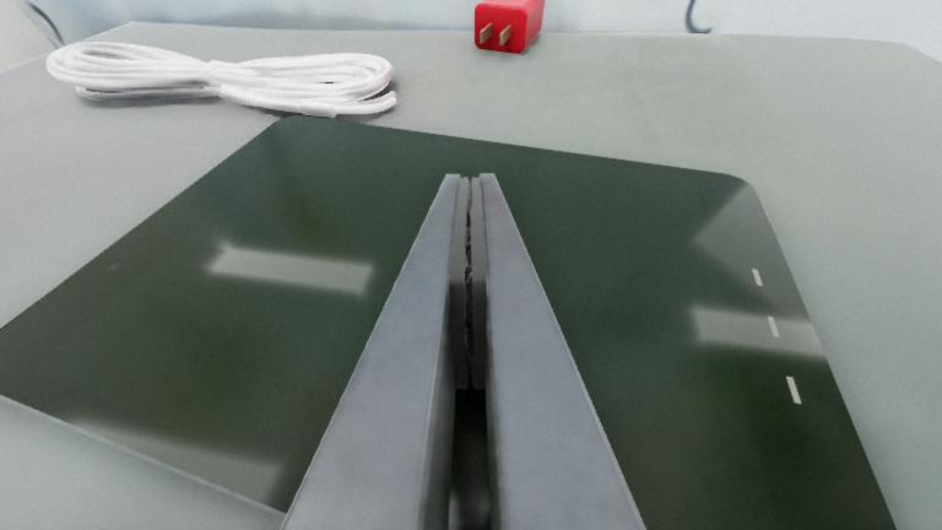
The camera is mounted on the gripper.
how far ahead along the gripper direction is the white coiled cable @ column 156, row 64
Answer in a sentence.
It's 4.6 inches.
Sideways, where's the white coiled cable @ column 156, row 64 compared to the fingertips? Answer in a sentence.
That's 6.7 inches left.
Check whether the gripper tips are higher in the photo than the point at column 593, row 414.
Yes.
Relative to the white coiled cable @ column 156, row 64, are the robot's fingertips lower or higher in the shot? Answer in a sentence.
The robot's fingertips are lower in the shot.
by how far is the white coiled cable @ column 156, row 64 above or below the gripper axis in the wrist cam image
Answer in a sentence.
Jog 1.6 inches up.
